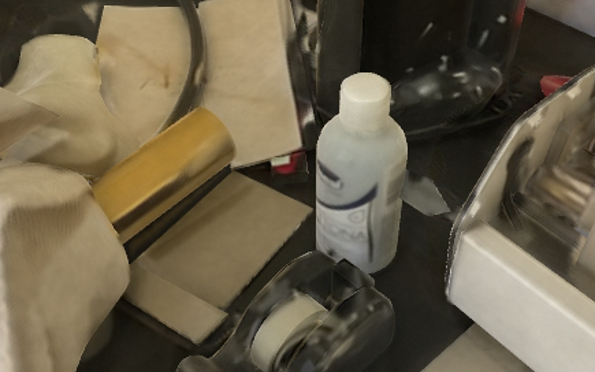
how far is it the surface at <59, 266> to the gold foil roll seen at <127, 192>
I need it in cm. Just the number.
7.4
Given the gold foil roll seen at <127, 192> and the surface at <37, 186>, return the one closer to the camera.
surface at <37, 186>
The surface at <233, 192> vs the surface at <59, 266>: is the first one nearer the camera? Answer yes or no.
No
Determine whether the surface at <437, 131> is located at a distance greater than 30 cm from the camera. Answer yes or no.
Yes
